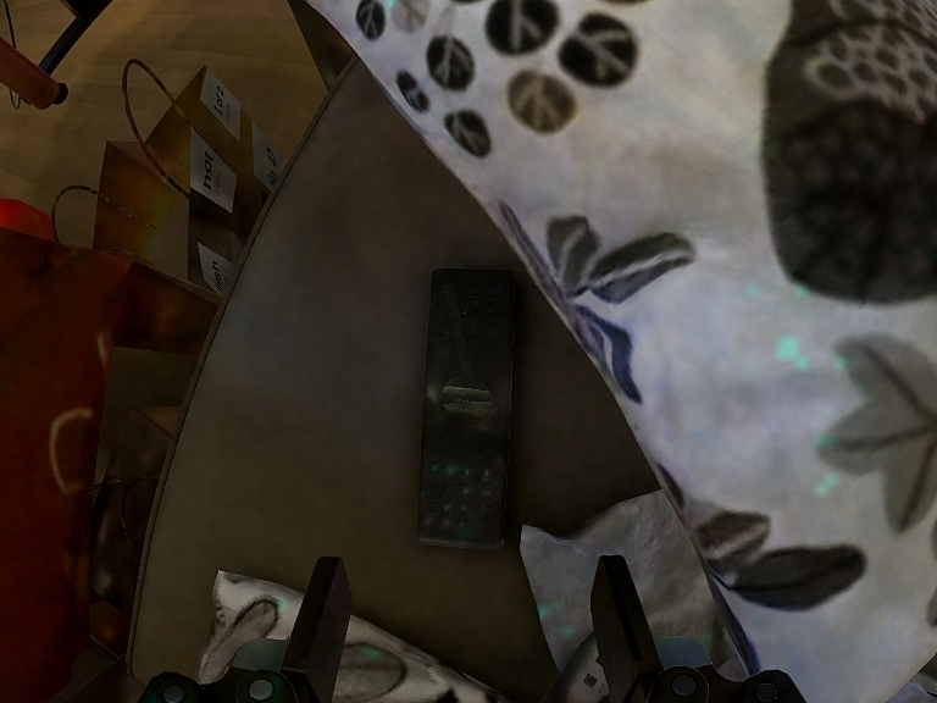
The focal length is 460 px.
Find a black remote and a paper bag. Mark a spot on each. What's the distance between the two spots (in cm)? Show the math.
Black remote: pixel (466, 314), depth ≈ 27.4 cm
Paper bag: pixel (183, 184), depth ≈ 55.9 cm
Offset in the image plane ≈ 47.7 cm
Depth offset = 55.9 − 27.4 = 28.5 cm
Distance = √(offset in the image plane² + depth offset²) = √(47.7² + 28.5²) = 55.6 cm
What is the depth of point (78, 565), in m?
0.39
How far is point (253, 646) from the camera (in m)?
0.08
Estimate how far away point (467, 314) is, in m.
0.27
